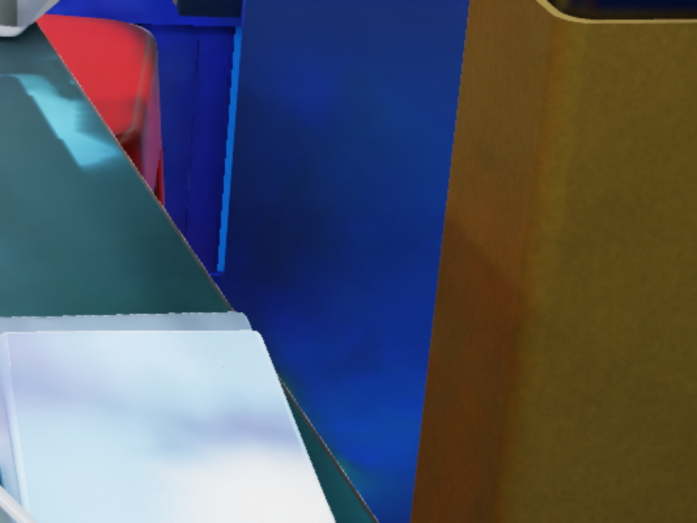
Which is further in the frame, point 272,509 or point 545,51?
point 545,51

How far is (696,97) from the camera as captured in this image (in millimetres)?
1453

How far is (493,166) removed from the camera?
4.982 feet

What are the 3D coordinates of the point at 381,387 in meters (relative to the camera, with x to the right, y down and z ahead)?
(0.035, 0.133, 2.657)

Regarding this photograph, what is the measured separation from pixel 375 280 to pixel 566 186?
1.471m

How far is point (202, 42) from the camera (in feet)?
9.025

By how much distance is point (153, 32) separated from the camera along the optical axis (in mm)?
2736

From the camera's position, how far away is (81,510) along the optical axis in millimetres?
793

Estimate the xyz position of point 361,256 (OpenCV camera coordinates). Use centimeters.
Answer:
(1.5, -0.5, 297.9)

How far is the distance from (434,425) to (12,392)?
2.602 feet

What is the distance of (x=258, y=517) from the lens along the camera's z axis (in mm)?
799

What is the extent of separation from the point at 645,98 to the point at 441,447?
0.302 metres

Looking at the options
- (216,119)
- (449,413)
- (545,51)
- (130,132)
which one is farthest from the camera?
(216,119)

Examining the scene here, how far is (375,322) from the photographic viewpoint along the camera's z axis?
9.220 feet

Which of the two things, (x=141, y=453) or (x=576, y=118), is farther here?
(x=576, y=118)

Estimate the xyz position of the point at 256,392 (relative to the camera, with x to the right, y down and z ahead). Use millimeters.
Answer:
(-32, 46, 881)

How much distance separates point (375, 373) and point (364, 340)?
0.268 ft

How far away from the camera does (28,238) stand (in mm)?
1005

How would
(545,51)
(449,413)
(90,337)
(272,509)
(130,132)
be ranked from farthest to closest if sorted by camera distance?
(130,132), (449,413), (545,51), (90,337), (272,509)

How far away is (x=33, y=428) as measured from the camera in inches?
33.12

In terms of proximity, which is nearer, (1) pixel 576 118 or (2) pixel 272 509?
(2) pixel 272 509

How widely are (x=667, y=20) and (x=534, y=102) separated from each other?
90mm

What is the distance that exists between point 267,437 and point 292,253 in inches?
83.59
